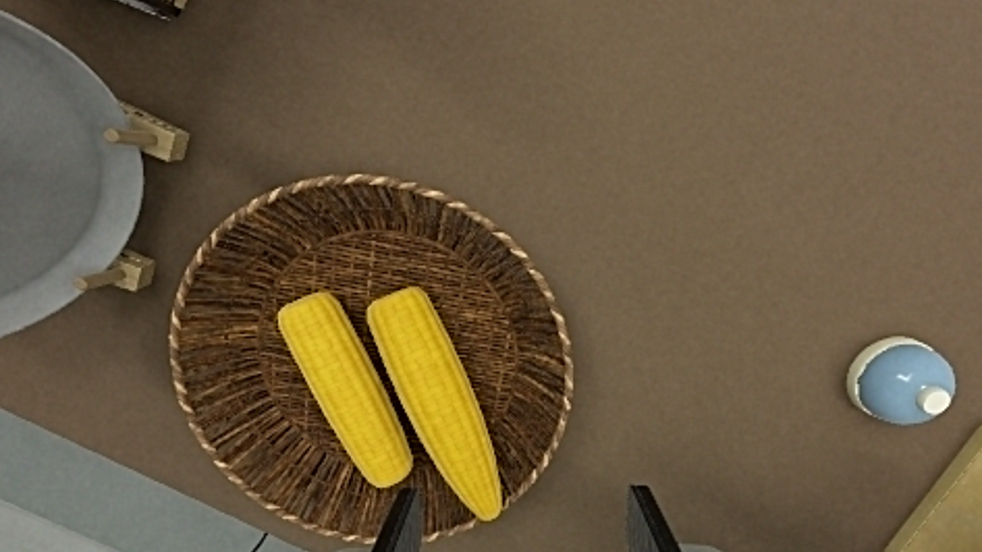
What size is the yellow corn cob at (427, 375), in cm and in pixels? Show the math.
True size: about 17.5 cm
Opposite edges: (391, 295), (492, 518)
Apparent size = sqrt((492 - 391)^2 + (518 - 295)^2) = 245 px
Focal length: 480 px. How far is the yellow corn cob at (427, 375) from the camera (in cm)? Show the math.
Distance = focal length * true size / apparent size = 480 * 17.5 / 245 = 34.3 cm
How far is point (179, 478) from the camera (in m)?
0.42
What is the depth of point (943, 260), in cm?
35.9
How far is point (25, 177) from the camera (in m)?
0.28
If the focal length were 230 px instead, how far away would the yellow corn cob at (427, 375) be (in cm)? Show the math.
Distance = focal length * true size / apparent size = 230 * 17.5 / 245 = 16.4 cm
